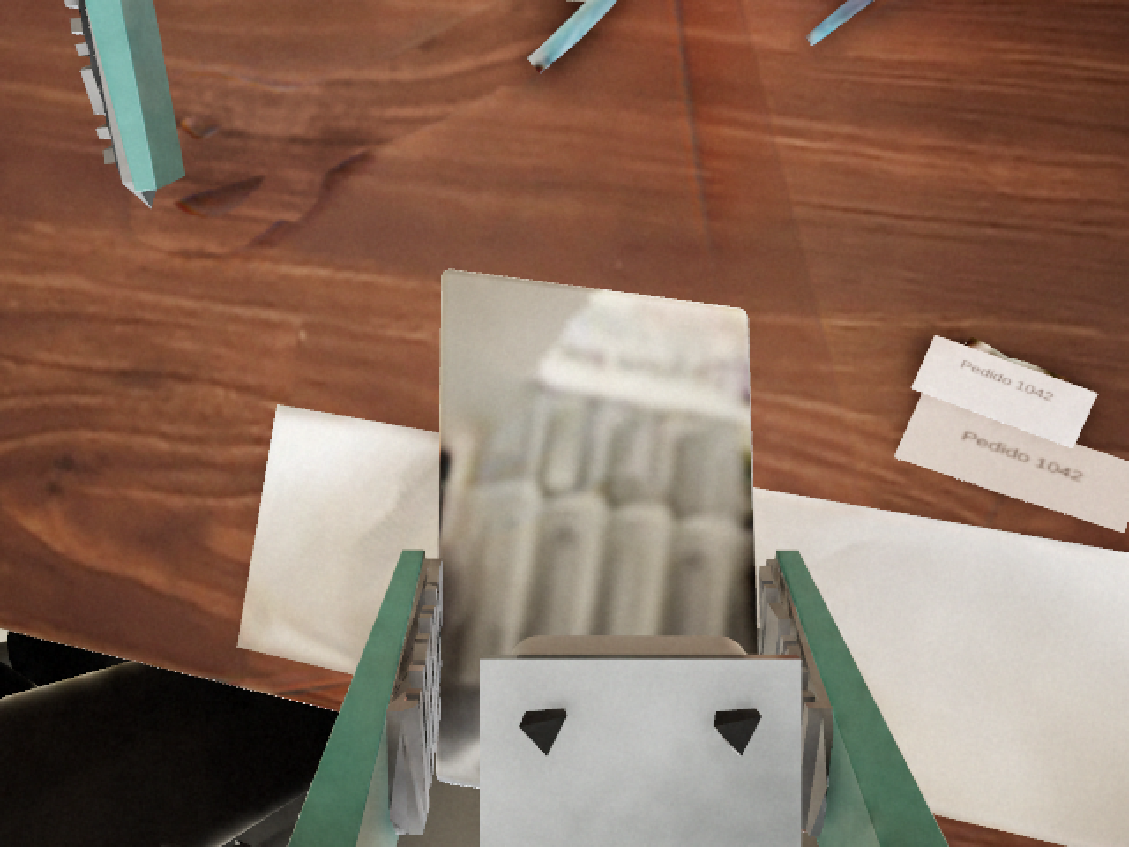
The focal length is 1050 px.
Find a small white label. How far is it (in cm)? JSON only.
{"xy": [1002, 401], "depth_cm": 36.0}
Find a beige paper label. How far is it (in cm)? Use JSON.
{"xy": [1016, 454], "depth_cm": 36.0}
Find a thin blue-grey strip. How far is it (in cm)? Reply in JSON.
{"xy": [565, 36], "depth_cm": 39.7}
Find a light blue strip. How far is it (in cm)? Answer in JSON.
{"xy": [824, 29], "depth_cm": 37.9}
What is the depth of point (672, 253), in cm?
39.4
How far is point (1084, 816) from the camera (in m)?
0.351
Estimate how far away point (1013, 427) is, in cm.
36.1
